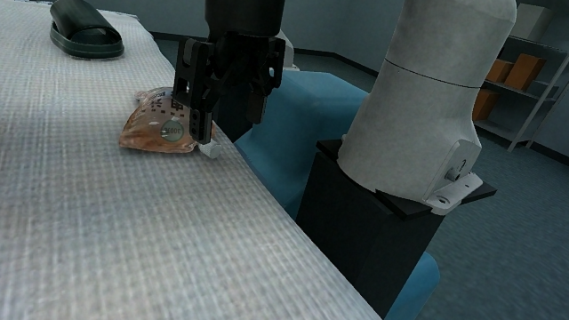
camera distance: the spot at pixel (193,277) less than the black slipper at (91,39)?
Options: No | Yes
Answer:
Yes
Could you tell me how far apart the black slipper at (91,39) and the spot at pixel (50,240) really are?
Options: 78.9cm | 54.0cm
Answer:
54.0cm
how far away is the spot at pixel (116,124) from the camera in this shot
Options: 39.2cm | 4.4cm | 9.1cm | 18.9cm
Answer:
39.2cm
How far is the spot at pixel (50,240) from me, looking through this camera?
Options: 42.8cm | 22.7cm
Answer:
22.7cm
